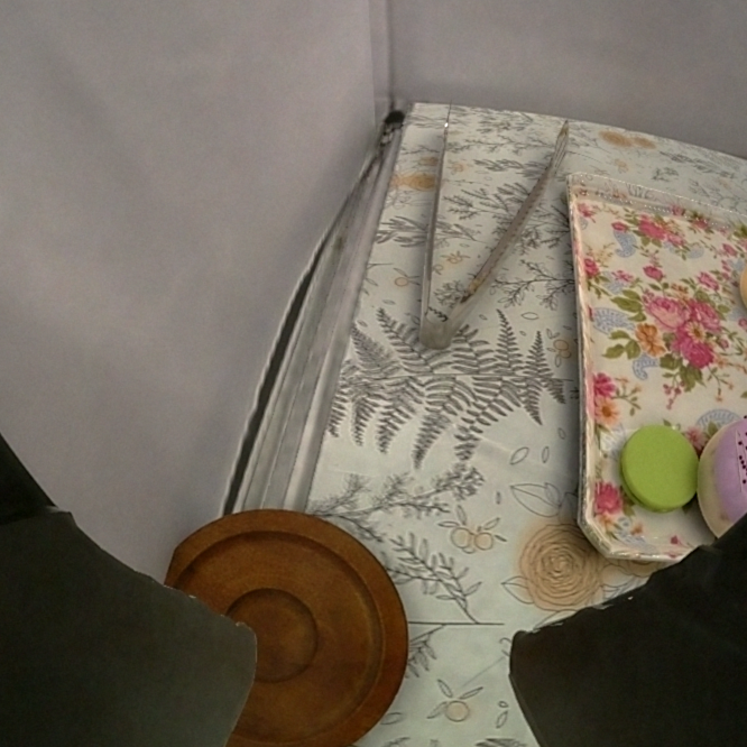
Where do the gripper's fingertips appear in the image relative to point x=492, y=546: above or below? In the image, the gripper's fingertips are below point x=492, y=546.
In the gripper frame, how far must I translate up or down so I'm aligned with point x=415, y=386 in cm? Aligning the fingers with point x=415, y=386, as seen in the wrist camera, takes a vertical move of 4 cm up.
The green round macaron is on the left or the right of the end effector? With respect to the fingers, the green round macaron is located on the right.
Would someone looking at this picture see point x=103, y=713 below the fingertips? Yes.
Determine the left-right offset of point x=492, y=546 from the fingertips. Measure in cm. The left-right offset of point x=492, y=546 with respect to the end effector is 5 cm to the right.
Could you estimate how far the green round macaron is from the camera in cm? Relative to the camera, the green round macaron sits at a depth of 18 cm.
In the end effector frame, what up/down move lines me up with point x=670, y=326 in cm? In gripper coordinates, the vertical delta from the gripper's pointing axis to point x=670, y=326 is 7 cm up.
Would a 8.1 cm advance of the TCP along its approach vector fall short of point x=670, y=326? Yes
